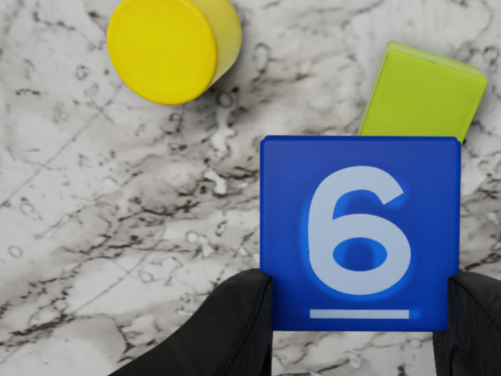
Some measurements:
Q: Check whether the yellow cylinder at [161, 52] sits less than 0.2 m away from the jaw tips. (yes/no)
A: Yes.
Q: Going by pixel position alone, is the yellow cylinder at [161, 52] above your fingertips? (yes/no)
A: Yes.
